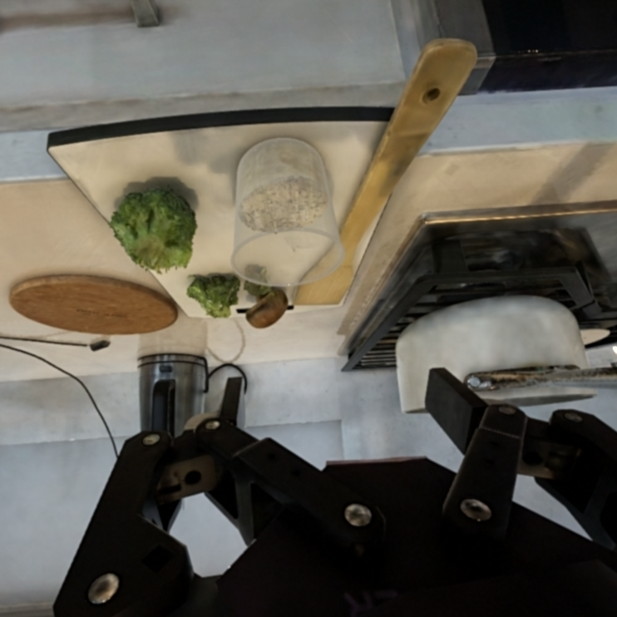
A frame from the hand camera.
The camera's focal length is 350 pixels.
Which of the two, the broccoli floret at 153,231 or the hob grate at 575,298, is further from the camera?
hob grate
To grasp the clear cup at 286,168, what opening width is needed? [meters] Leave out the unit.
0.058
